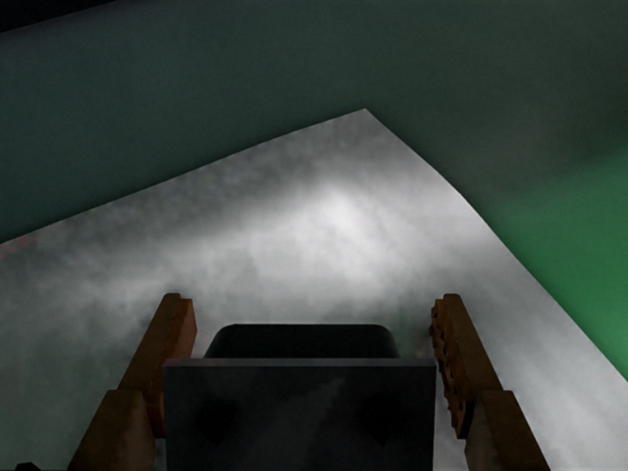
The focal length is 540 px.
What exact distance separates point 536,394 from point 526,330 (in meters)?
0.018

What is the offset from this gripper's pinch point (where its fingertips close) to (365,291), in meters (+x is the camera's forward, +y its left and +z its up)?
(0.012, -0.016, 0.005)

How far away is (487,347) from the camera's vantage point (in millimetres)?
149

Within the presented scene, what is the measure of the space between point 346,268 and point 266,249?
2.5 centimetres

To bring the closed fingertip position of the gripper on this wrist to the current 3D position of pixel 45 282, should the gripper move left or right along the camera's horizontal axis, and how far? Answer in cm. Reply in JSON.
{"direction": "left", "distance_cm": 7.9}

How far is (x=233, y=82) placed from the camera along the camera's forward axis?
208 millimetres

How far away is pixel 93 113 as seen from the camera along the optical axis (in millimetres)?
201

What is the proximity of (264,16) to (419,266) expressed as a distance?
13.2cm

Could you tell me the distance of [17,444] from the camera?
137 mm

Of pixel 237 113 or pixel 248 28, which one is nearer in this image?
pixel 237 113

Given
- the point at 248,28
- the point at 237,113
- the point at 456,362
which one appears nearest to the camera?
the point at 456,362

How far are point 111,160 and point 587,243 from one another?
16.4 cm

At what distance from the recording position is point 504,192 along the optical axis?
18.3 centimetres

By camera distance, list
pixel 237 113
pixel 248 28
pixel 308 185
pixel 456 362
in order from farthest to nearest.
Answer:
pixel 248 28
pixel 237 113
pixel 308 185
pixel 456 362

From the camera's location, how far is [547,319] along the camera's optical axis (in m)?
0.154

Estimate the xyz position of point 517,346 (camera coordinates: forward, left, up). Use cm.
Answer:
(15.0, -5.7, -3.1)

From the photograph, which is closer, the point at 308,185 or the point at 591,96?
the point at 308,185

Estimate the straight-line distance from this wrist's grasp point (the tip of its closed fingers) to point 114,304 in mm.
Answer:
58

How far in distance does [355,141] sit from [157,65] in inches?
3.46

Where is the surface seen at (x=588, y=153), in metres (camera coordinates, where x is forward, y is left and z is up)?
(0.191, -0.098, 0.029)

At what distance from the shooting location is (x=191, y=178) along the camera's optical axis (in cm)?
17.9

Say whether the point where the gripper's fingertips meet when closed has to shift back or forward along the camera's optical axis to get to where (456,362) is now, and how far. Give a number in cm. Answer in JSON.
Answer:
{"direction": "back", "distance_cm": 2.3}

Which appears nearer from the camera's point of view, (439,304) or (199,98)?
(439,304)

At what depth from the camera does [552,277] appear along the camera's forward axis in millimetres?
167

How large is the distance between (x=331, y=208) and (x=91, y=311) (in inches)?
3.05

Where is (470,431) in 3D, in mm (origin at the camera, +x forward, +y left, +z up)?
(115, -34, -42)

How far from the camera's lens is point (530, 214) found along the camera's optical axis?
0.179 metres
